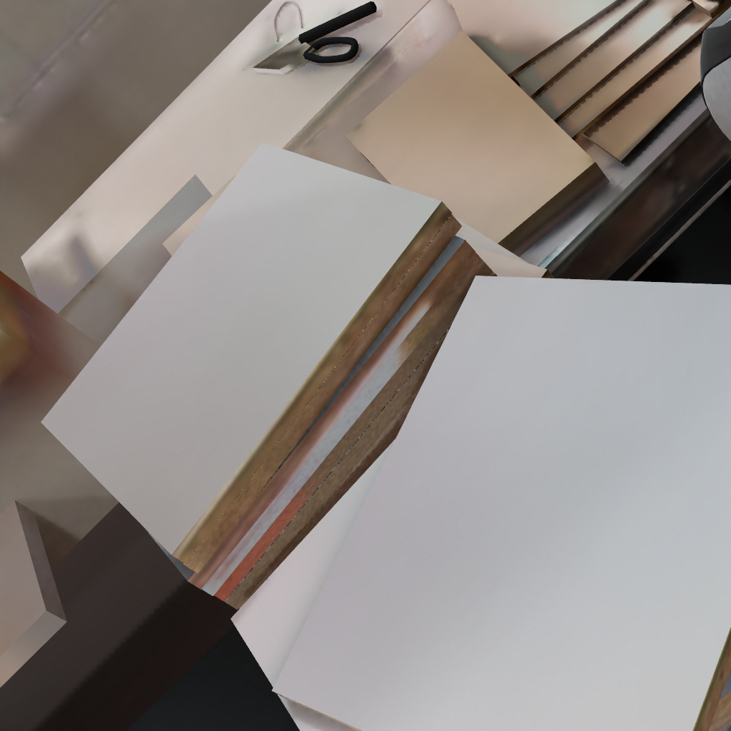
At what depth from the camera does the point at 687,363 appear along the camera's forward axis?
60.2 centimetres

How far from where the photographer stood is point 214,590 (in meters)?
0.755

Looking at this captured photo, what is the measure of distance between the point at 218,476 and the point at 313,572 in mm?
88

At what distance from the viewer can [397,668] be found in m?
0.607

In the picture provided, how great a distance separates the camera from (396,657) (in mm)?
611

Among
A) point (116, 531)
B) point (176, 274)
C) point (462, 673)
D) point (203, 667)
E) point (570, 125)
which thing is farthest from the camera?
point (116, 531)

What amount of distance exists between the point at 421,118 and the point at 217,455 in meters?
0.540

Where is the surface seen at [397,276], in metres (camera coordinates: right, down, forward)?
(0.021, -0.056, 0.753)

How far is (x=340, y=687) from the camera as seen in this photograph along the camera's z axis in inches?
24.52

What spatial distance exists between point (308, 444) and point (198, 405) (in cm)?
8.8

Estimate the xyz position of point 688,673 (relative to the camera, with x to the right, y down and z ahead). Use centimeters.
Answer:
(13.8, 13.2, 51.1)

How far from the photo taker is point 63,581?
1.349 metres

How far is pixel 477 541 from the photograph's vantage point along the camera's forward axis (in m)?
0.621

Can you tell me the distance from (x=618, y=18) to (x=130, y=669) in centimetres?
78.3

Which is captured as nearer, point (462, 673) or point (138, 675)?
point (462, 673)

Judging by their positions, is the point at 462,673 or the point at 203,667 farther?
the point at 203,667

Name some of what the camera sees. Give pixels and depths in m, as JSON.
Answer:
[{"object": "wooden offcut", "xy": [450, 152], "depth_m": 1.112}, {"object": "thin flat sheet", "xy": [579, 87], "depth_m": 1.067}, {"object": "particleboard panel", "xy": [450, 292], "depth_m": 0.769}]

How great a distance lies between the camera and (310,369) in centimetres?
74.0
